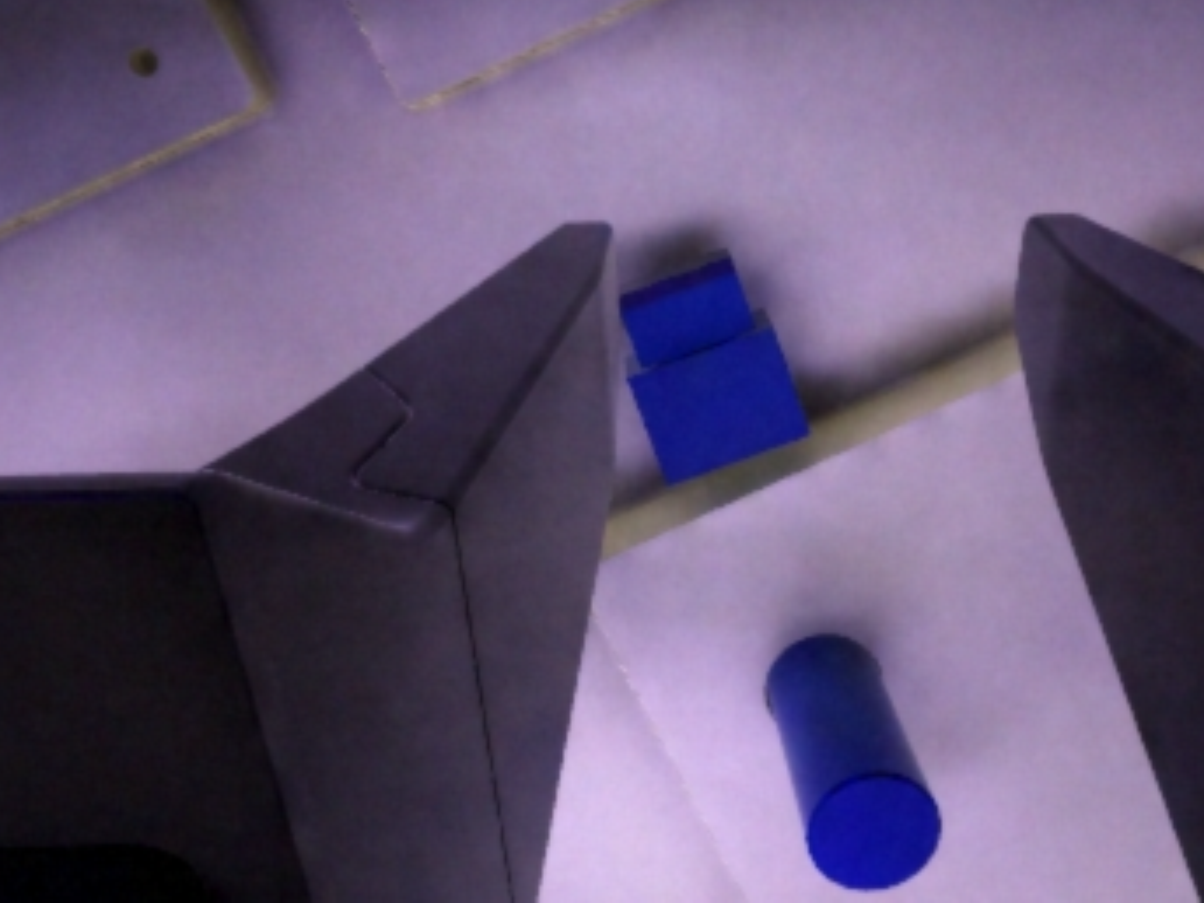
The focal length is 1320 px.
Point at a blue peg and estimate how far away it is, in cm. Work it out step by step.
Pixel: (866, 778)
Opposite edges: (791, 778), (911, 745)
Size in pixels = sqrt((911 - 791)^2 + (778 - 745)^2) = 124 px
Physical size: about 1.5 cm
Depth = focal length * physical size / size in pixels = 1320 * 1.5 / 124 = 16.0 cm
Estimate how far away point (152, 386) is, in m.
0.181
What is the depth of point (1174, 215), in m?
0.188
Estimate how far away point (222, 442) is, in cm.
18.4
